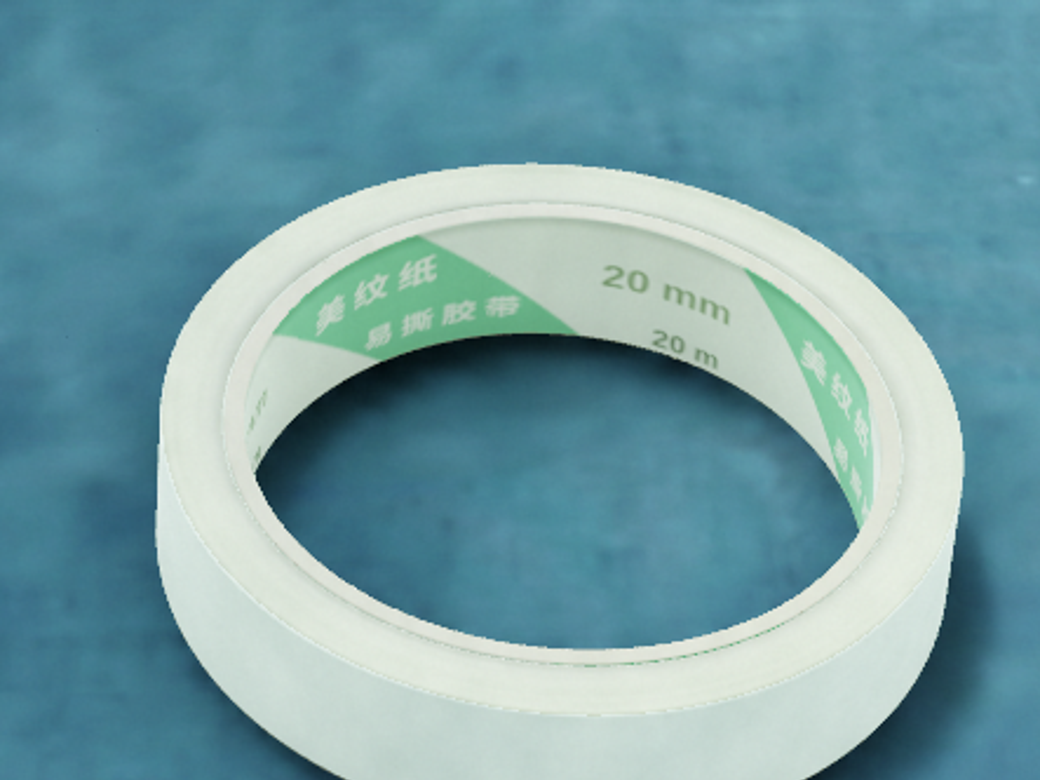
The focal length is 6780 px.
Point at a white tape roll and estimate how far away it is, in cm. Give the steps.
Location: (395, 292)
Edges: (157, 498), (960, 498)
Apparent span = 960 - 157 = 803 px
Physical span ~ 9.6 cm
Distance = focal length * physical span / apparent span = 6780 * 9.6 / 803 = 81.1 cm
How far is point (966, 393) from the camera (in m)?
0.86
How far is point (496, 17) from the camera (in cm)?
90.9
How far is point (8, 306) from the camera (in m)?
0.86
